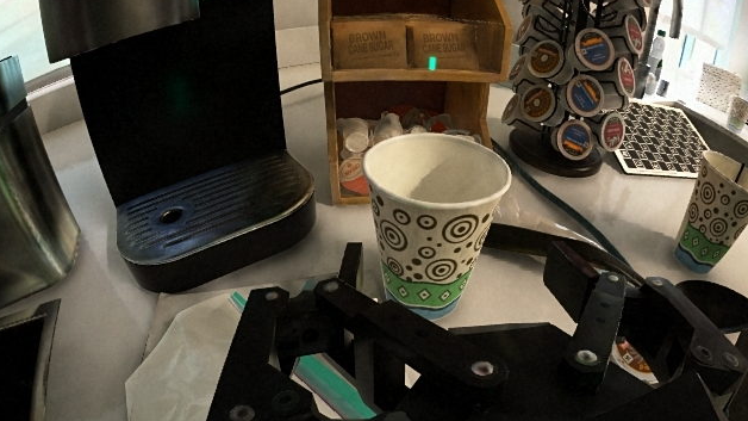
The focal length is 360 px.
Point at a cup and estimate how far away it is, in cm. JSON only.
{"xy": [428, 229], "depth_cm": 19.0}
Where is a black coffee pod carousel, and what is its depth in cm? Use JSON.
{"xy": [580, 24], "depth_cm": 36.7}
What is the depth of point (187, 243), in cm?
25.5
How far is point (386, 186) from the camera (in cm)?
24.7
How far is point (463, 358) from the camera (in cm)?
7.2
